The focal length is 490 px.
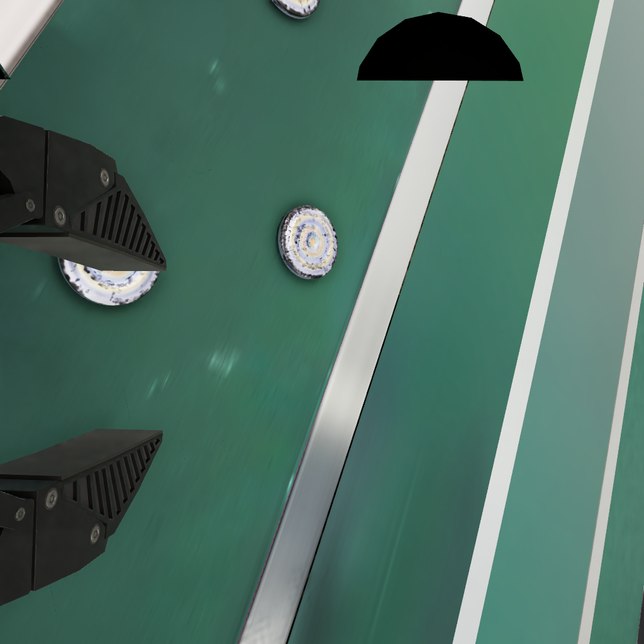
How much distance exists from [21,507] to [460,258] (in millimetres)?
386

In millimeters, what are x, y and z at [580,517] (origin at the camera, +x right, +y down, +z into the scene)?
(311, 236, 590)

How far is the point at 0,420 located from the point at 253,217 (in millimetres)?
167

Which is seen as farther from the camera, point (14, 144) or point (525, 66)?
point (525, 66)

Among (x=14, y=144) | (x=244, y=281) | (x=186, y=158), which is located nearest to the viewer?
(x=14, y=144)

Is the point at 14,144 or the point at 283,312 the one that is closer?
the point at 14,144

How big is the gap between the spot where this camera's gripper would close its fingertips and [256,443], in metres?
0.12

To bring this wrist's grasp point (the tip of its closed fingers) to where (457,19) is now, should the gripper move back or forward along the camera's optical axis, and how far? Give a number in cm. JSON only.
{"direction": "back", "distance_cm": 18.4}

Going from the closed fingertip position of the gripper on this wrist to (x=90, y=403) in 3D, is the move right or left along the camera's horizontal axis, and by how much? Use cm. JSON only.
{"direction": "left", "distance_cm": 3.5}

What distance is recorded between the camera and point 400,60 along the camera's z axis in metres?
0.02

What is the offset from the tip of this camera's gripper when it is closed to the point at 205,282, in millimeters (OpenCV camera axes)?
(10, -33, 74)

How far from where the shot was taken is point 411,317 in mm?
388

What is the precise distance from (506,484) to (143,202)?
1.369 ft

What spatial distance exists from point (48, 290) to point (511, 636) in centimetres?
51.8

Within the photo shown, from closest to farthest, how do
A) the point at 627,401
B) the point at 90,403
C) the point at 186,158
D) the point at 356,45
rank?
the point at 90,403 → the point at 186,158 → the point at 356,45 → the point at 627,401

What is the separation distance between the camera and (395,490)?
372 millimetres

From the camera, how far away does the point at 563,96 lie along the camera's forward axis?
577mm

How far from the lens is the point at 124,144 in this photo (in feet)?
0.81

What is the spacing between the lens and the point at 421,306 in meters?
0.40

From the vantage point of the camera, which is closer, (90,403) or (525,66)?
(90,403)

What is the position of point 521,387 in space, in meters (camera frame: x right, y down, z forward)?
(0.205, 0.067, 0.502)

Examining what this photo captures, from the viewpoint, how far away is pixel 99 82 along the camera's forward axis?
240 mm

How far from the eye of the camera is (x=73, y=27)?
0.23 metres

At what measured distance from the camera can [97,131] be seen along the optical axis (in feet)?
0.78

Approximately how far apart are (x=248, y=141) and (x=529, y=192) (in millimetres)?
346

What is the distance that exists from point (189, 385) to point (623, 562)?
71.9cm

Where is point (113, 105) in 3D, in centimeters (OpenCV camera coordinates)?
(-10.4, -10.8, 24.4)
